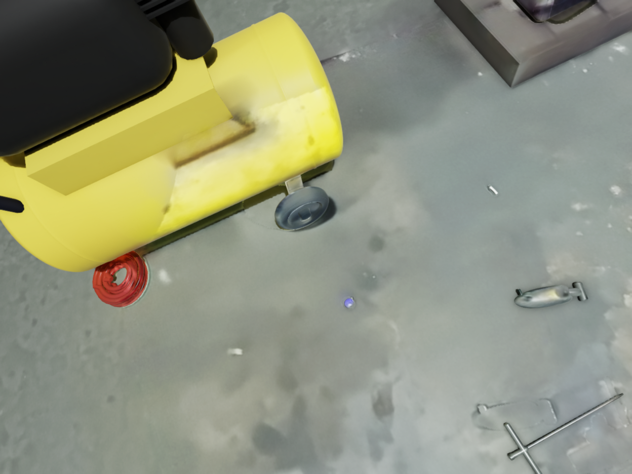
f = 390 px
1. dist the spot at pixel [134, 343] to the blue-grey wheel seen at [302, 201] in m? Format: JSON
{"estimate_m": 0.472}
2. Is the blue-grey wheel seen at [302, 201] less than 0.5 m away from where the picture was taken? Format: JSON
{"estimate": false}
3. Estimate depth: the spot at pixel [50, 78]. (Unit: m) Format: JSON
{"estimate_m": 0.419}
4. Say which is more distant from the camera: the spot at pixel [345, 438] or the spot at pixel [224, 37]. Format: JSON
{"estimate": "spot at pixel [224, 37]"}
5. Along the viewing direction, how far away is the spot at pixel [369, 63] in m? Format: JSON
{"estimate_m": 0.897}
6. Which of these two is further from the camera: the spot at pixel [134, 343], the spot at pixel [217, 7]? Format: JSON
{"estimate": "spot at pixel [217, 7]"}
7. What's the depth of the spot at pixel [291, 322] in this frame in m? Format: JSON
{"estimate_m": 0.751}
